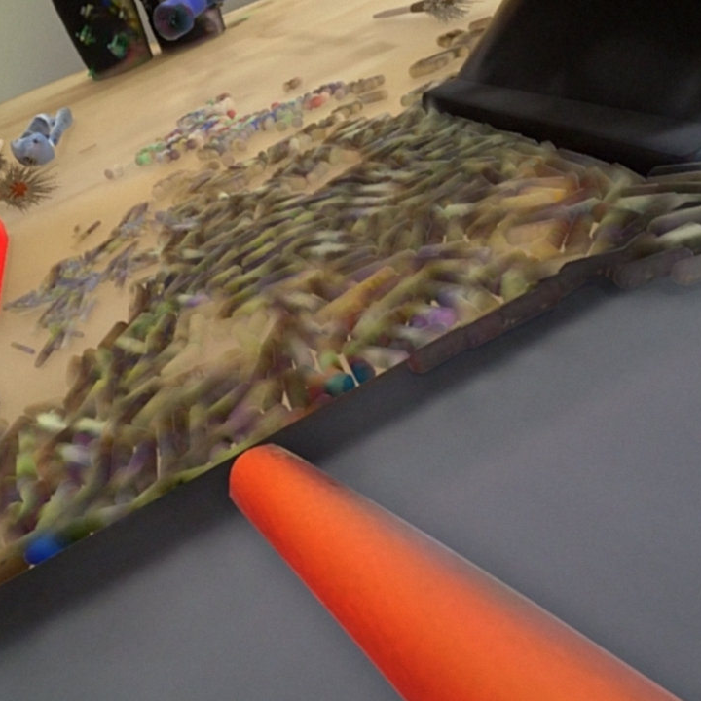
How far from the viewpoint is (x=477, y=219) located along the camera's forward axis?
9.5 cm

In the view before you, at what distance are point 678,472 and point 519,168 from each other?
0.078 m

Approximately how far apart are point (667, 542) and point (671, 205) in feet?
0.201

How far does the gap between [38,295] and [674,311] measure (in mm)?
155

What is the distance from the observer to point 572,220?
8.8 cm

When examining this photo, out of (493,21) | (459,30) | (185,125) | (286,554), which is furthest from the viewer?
(185,125)

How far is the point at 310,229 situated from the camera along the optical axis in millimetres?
114

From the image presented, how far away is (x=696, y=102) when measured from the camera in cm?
9.8

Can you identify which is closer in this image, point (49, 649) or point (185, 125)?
point (49, 649)

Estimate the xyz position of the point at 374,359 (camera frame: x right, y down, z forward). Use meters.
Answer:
(0.004, 0.002, 0.074)

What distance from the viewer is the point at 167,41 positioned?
0.411m

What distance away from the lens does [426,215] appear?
10.3 centimetres

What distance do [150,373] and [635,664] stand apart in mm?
84

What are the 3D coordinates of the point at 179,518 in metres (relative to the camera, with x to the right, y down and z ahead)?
(-0.024, 0.024, 0.060)

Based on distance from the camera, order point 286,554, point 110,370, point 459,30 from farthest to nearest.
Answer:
1. point 459,30
2. point 110,370
3. point 286,554

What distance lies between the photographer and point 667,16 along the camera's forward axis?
0.107 meters

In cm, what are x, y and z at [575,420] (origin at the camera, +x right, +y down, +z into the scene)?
(2.7, 0.9, 5.7)

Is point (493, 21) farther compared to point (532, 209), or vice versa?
point (493, 21)

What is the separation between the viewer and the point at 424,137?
134 millimetres

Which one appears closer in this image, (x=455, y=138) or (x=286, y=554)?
(x=286, y=554)

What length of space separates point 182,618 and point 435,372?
0.154 feet

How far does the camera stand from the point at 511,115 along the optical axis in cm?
12.2

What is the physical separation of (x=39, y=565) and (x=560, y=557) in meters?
0.068
